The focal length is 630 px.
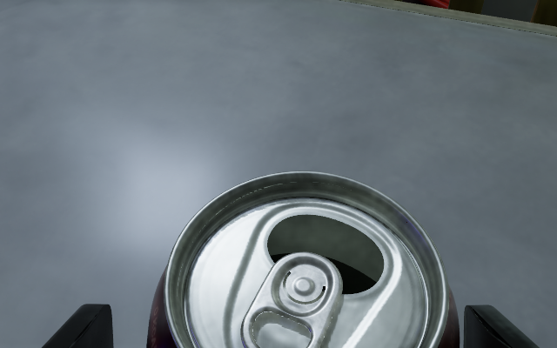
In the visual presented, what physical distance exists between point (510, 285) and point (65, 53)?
0.262m

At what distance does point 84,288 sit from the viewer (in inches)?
10.16

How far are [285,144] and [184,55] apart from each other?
0.290ft

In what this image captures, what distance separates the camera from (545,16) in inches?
18.08

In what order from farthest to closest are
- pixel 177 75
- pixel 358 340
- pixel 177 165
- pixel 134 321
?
pixel 177 75 > pixel 177 165 > pixel 134 321 > pixel 358 340

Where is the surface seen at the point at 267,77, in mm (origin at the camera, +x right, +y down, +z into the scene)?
(-6, -52, 340)

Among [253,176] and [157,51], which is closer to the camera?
[253,176]

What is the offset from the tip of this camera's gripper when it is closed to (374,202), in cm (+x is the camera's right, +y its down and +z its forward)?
(1.8, -3.4, -3.3)

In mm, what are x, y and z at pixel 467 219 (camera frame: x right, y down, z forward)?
(84, 20, 279)

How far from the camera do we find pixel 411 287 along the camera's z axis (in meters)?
0.123

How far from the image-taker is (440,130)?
0.313m

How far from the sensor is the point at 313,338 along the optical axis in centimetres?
11.4

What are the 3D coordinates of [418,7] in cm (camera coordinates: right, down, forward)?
(8.4, -10.1, 38.0)

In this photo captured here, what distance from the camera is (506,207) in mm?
283

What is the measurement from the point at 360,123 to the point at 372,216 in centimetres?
18.6

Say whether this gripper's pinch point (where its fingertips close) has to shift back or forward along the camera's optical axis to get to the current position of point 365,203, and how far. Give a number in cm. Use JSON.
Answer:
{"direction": "back", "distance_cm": 3.2}

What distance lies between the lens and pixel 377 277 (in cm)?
16.3

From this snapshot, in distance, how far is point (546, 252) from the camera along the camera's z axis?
0.267m

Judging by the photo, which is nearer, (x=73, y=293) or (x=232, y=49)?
(x=73, y=293)

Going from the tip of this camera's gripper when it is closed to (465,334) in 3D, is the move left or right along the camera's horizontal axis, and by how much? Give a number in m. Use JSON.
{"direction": "right", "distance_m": 0.043}

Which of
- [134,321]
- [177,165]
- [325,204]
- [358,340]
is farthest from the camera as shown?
[177,165]

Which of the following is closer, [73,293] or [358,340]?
[358,340]

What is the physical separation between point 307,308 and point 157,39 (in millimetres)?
274

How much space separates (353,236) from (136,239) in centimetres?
14.3

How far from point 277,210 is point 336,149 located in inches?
6.84

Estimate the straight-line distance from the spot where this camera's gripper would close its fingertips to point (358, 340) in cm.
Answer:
5.3

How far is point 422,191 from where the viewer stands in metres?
0.289
